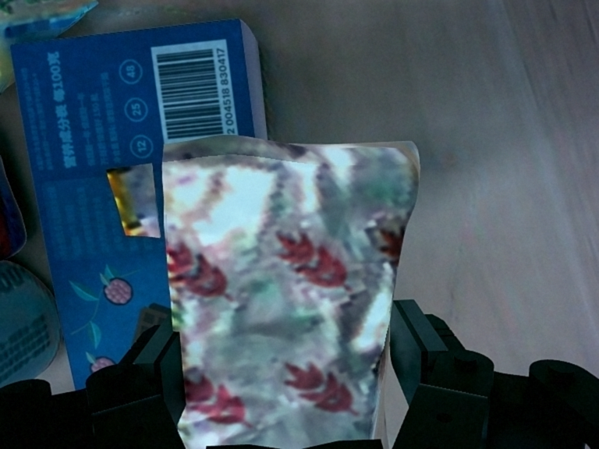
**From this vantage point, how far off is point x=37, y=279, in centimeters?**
25.8 cm

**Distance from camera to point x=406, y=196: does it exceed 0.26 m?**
no

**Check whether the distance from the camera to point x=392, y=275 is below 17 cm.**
yes

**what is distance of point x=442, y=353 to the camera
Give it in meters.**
0.110 m

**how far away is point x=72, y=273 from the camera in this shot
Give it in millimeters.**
210 mm

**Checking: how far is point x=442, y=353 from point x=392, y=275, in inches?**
1.1 in

